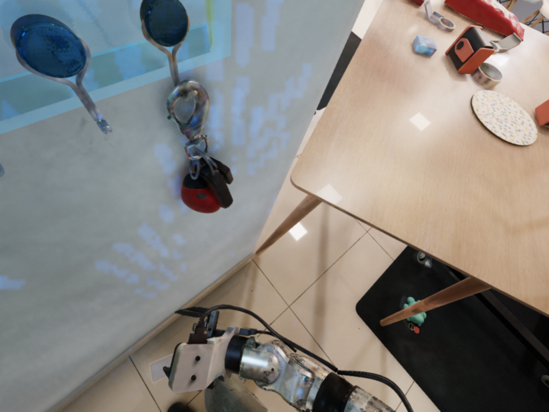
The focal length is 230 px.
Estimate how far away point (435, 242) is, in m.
0.446
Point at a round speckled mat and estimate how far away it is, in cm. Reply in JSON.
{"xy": [501, 120], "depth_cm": 63.6}
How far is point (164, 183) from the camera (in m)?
0.199
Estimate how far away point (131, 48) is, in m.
0.104
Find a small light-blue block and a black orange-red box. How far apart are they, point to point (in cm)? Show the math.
Small light-blue block: pixel (420, 45), depth: about 68.9 cm
Black orange-red box: pixel (466, 58), depth: about 66.2 cm
Gap in the image plane: about 12.8 cm
Depth gap = 68.9 - 66.2 = 2.7 cm
Distance = sqrt(gap in the image plane^2 + depth gap^2) = sqrt(12.8^2 + 2.7^2) = 13.1 cm
